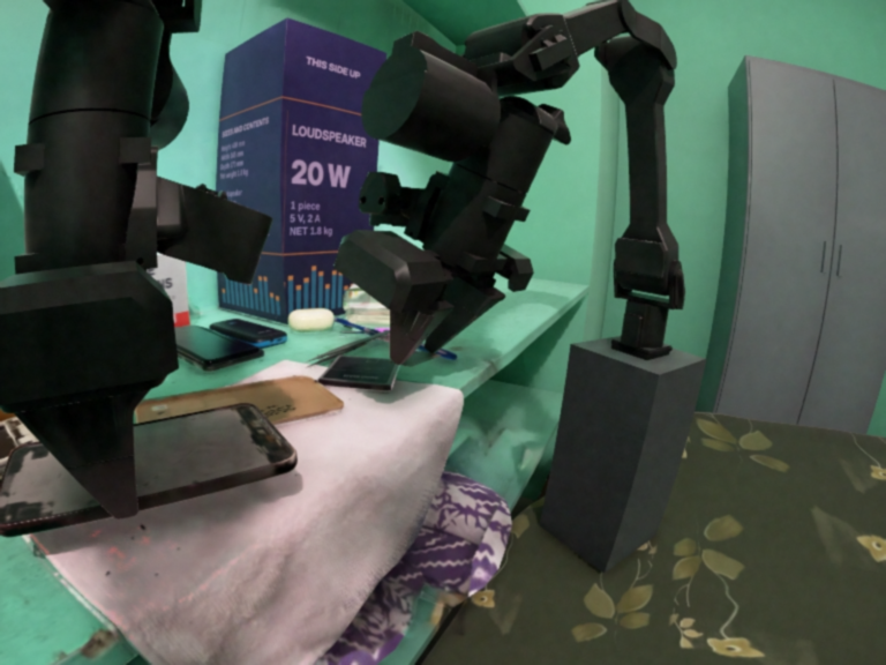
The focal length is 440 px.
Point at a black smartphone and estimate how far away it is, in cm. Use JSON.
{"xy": [215, 353], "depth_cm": 39.6}
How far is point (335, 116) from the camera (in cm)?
55.1
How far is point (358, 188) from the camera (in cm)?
61.9
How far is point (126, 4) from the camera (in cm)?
10.1
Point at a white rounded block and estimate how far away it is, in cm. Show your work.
Location: (321, 316)
Opposite edges: (288, 320), (334, 320)
Span in pixels = 334 − 288 = 46 px
True span ≈ 5.9 cm
Distance from the camera = focal length × true span / span in pixels = 440 × 5.9 / 46 = 56.4 cm
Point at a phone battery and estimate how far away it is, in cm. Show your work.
Location: (340, 376)
Opposite edges: (326, 370), (396, 375)
Span in pixels = √((396 − 326)² + (375 − 370)²) = 70 px
True span ≈ 6.4 cm
Distance from the camera = focal length × true span / span in pixels = 440 × 6.4 / 70 = 40.2 cm
